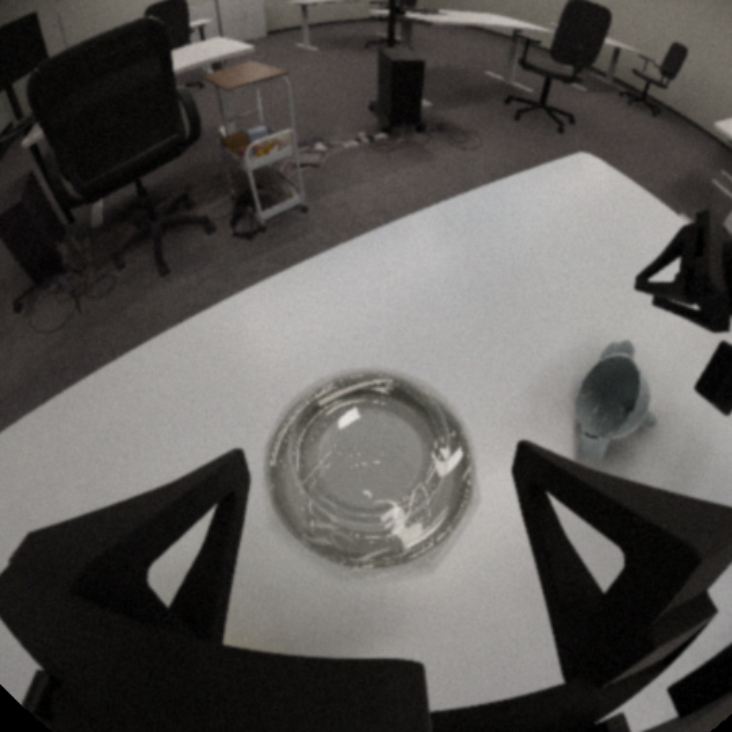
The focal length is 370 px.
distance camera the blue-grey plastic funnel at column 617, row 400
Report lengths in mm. 304
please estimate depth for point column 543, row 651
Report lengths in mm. 212
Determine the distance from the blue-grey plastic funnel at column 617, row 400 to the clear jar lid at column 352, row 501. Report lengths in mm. 312
